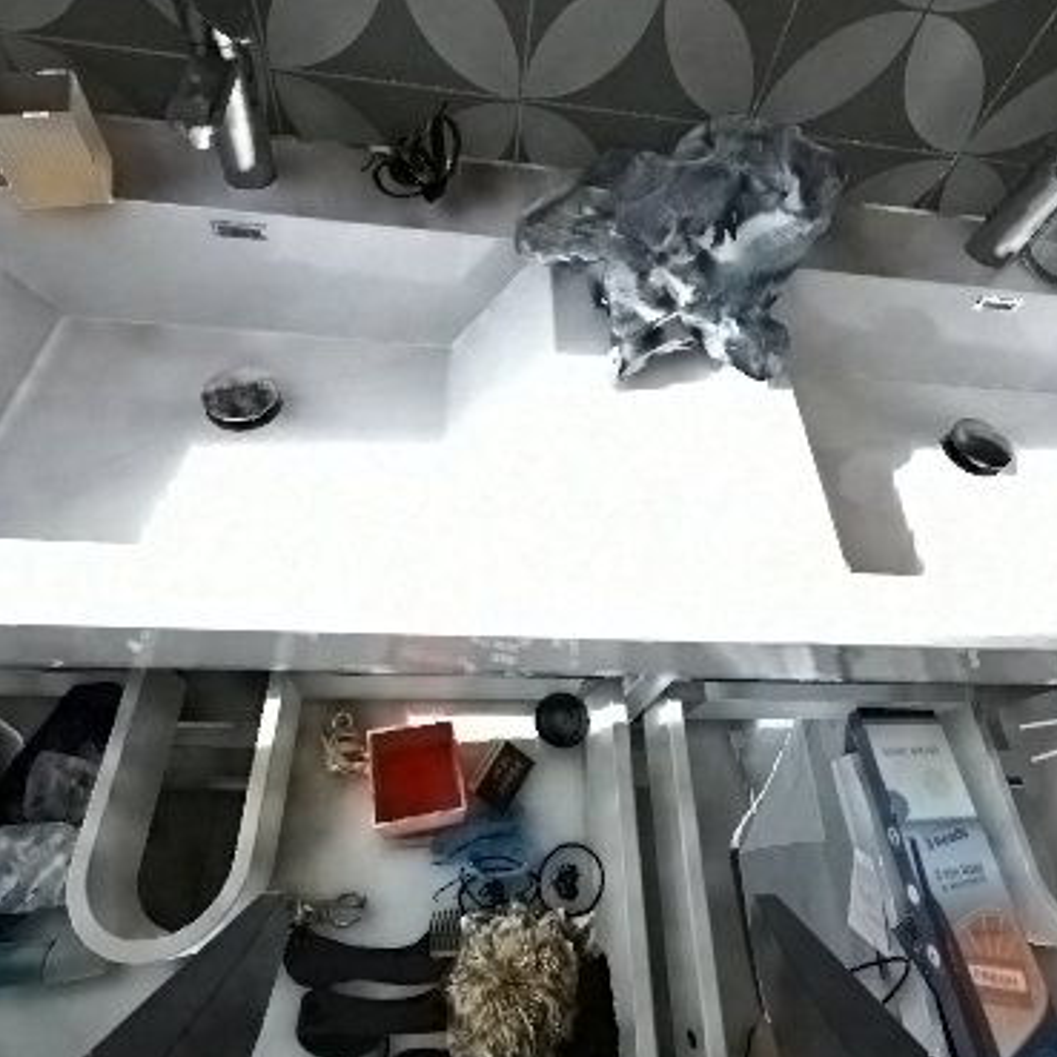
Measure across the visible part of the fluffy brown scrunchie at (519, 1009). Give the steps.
Actual size ≈ 9.9 cm
Edge pixels: (450, 965), (578, 1010)
Size in pixels = √((578 − 450)² + (1010 − 965)²) = 136 px
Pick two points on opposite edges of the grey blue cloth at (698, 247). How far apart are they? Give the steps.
Actual size ≈ 23.4 cm
Edge pixels: (521, 254), (810, 244)
Size in pixels = √((810 − 521)² + (254 − 244)²) = 289 px
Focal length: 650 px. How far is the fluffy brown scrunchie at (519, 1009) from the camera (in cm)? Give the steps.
Distance = focal length × actual size / size in pixels = 650 × 9.9 / 136 = 47.3 cm
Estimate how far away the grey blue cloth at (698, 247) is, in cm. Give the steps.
Distance = focal length × actual size / size in pixels = 650 × 23.4 / 289 = 52.6 cm
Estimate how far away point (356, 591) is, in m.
0.393
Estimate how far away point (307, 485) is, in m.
0.566
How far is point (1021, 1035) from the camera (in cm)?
48.3
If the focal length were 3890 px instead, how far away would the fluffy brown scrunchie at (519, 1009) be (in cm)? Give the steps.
Distance = focal length × actual size / size in pixels = 3890 × 9.9 / 136 = 283.2 cm
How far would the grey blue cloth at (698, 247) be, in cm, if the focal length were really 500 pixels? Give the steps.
Distance = focal length × actual size / size in pixels = 500 × 23.4 / 289 = 40.5 cm
